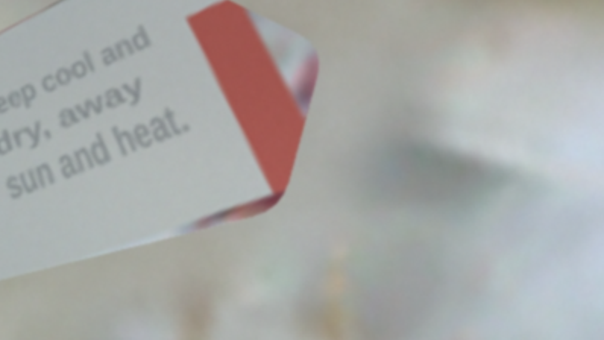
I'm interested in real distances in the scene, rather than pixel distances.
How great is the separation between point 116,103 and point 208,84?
20mm

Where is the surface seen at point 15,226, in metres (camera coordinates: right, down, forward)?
(-0.060, 0.012, 0.171)

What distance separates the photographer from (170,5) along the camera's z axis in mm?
170

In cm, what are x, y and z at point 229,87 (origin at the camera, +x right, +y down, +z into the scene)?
(-1.5, -1.7, 16.8)

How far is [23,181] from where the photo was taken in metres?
0.171

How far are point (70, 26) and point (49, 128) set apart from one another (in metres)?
0.022

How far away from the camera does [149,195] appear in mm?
168

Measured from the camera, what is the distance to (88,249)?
0.169m

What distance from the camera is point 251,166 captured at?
166mm

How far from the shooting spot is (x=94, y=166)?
170 millimetres

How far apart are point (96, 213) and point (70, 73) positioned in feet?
0.098

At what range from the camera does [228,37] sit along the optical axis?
16.8cm

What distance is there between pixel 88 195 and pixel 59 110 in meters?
0.019

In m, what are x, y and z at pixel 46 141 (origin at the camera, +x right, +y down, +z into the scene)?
(-0.054, -0.006, 0.171)

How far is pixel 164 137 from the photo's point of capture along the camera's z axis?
169mm

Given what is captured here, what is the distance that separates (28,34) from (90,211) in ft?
0.132

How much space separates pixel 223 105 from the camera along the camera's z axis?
0.550ft
